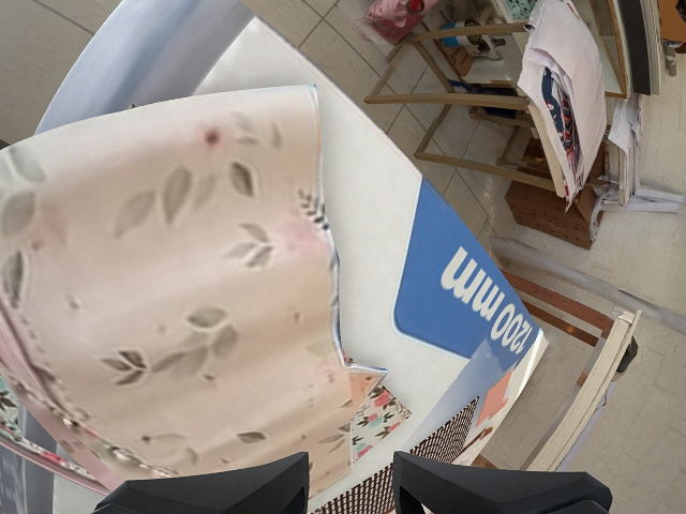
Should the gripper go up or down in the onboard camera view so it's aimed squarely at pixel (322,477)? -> down
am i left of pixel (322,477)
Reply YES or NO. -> NO
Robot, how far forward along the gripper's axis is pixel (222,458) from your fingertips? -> 1.4 cm
